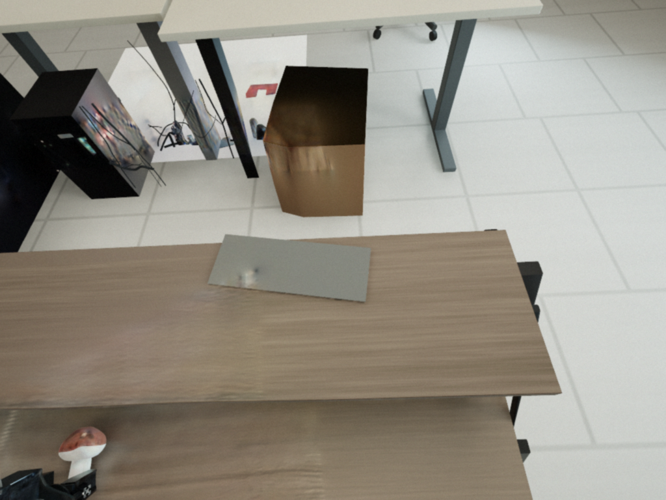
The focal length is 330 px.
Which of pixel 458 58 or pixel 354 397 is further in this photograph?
pixel 458 58

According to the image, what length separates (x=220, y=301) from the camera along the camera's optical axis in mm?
413

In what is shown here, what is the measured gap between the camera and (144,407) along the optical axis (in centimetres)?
48.6

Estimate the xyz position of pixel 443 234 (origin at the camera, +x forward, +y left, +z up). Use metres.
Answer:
(0.443, -0.147, 0.020)

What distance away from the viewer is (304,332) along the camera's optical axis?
38.7 centimetres

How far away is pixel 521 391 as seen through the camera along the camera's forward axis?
0.34 m

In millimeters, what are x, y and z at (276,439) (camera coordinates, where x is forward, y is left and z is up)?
(456, 78, -257)

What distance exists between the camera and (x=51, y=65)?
1568mm

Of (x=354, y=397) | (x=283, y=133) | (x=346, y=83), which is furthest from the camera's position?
(x=346, y=83)

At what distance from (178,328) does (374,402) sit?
0.28 m

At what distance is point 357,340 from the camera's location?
0.38 metres

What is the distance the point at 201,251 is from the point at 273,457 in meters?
0.29

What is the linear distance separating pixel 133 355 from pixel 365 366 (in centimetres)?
26.5

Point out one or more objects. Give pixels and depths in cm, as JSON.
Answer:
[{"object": "flat grey sheet", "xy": [280, 265], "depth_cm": 43.0}]

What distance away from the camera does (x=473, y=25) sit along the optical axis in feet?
4.29

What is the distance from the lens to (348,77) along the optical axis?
135.8cm

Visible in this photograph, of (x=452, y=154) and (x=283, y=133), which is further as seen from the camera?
(x=452, y=154)

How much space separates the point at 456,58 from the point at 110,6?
1.30m
